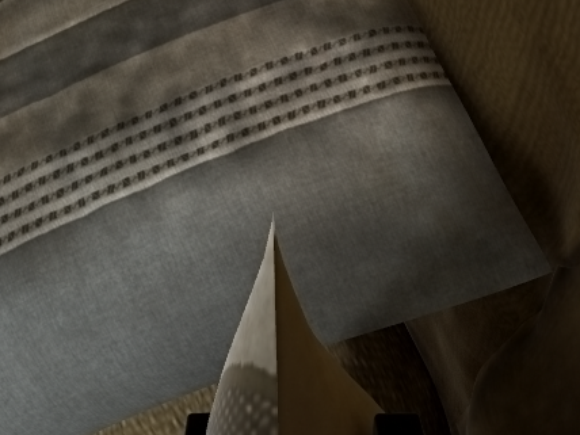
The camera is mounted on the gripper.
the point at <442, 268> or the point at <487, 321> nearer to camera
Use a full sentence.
Depth-wise, of the point at <442, 268> and the point at <487, 321>, the nearer is the point at <442, 268>.
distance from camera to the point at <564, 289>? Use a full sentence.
The distance from the camera to the point at <564, 289> comes out to 16.7 inches.
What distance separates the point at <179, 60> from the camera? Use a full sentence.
The distance from the camera to the point at <179, 60> is 17.0 inches.
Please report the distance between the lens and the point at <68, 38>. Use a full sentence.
Seen from the camera, the point at <68, 38> lies at a depth of 17.5 inches.
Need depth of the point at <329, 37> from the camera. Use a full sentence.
From where the picture was taken, the point at <329, 37> is about 17.0 inches away.
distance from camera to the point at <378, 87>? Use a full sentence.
The range from the camera to the point at <378, 87> is 16.7 inches.
